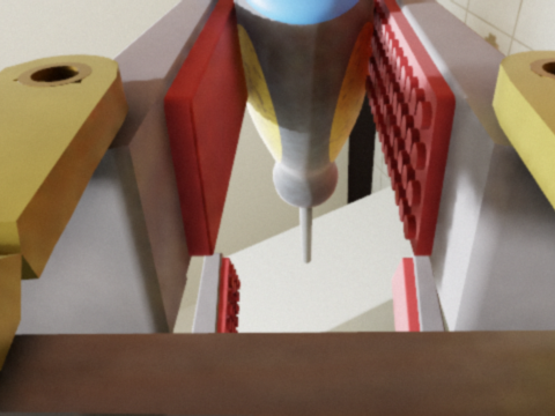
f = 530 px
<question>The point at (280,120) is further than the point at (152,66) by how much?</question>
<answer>4.3 centimetres.</answer>
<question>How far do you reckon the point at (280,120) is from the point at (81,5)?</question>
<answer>167.9 centimetres.</answer>
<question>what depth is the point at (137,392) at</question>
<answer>2.5 centimetres.</answer>
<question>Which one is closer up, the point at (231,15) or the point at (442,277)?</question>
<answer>The point at (442,277).</answer>
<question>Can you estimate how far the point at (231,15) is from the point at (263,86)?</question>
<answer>1.5 centimetres.</answer>
